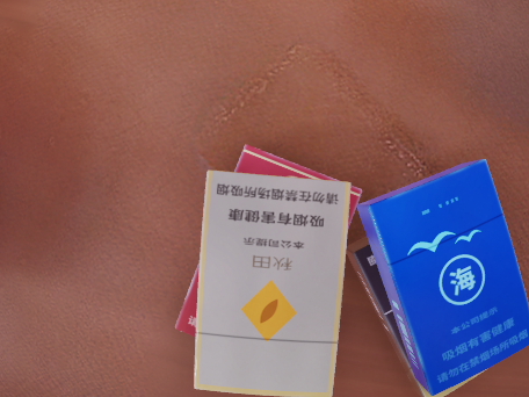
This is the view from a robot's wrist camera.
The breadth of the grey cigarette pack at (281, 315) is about 2.2 in.
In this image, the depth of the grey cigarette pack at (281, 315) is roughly 6.1 in.
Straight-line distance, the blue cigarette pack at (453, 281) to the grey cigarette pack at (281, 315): 2.8 in.
